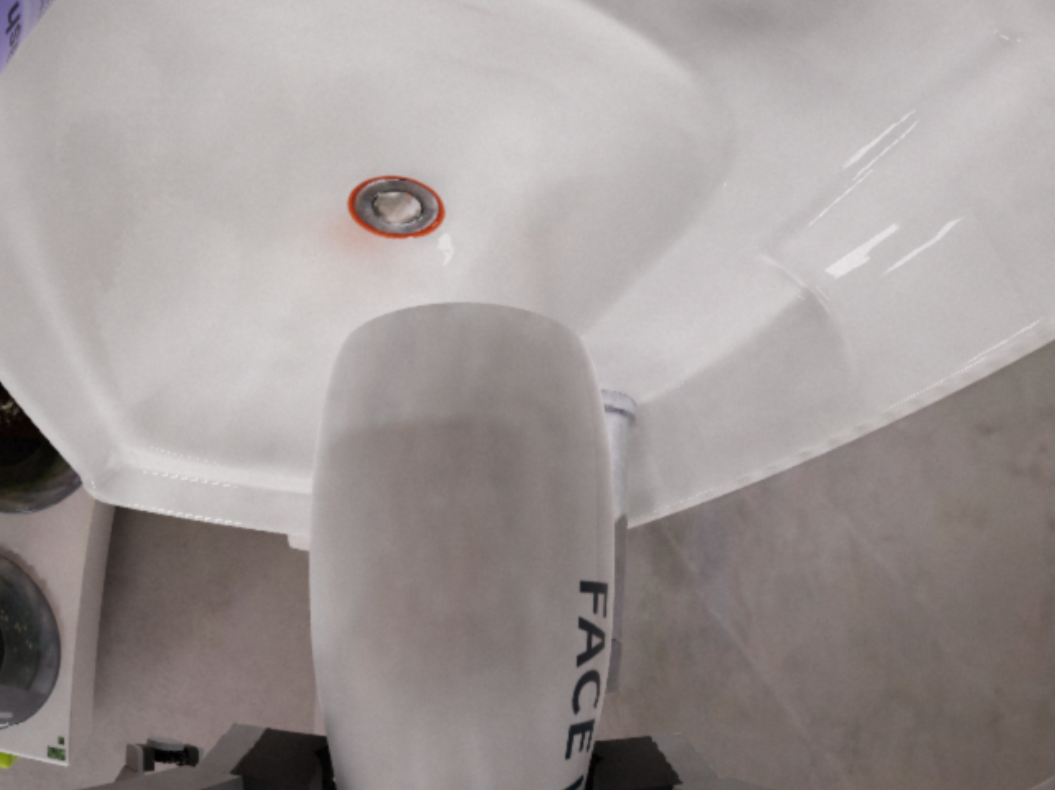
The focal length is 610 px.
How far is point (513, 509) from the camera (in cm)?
6.5
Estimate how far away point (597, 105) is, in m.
0.28
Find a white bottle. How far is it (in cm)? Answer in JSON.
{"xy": [459, 404], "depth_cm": 6.9}
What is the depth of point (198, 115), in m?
0.28
